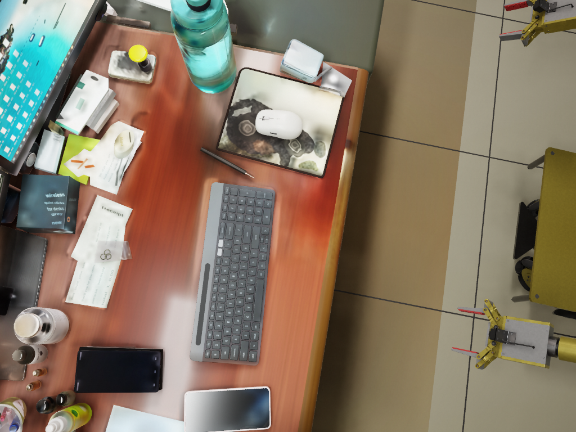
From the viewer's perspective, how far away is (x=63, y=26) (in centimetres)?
99.4

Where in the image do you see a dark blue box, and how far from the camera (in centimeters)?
[43, 205], 103.1 centimeters

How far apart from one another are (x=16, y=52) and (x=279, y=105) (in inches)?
20.49

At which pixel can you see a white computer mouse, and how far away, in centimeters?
(275,121), 111.1 centimeters

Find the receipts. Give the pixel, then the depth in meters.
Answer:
[107,219], 1.076 meters

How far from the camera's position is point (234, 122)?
1.140 metres

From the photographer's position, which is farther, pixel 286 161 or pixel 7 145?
pixel 286 161

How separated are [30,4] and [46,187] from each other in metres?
0.343

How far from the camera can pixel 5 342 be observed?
100.4cm

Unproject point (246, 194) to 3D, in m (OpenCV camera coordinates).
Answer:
(-0.088, -0.044, 1.092)

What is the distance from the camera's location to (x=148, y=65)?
112.5cm

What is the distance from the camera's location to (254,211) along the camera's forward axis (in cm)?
108.9

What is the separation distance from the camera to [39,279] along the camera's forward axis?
1035mm

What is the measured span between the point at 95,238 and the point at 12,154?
0.222 m

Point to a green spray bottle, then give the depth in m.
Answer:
[76,418], 0.910 m

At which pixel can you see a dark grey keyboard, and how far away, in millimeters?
[232,265], 1056 millimeters

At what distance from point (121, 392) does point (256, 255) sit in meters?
0.363

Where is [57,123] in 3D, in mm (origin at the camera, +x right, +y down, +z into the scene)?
(-476, -191, 1074)

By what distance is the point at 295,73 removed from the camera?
3.771 feet

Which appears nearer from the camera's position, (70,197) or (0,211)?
(0,211)

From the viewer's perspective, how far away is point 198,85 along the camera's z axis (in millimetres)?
1120

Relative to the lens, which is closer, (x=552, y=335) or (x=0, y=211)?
(x=0, y=211)
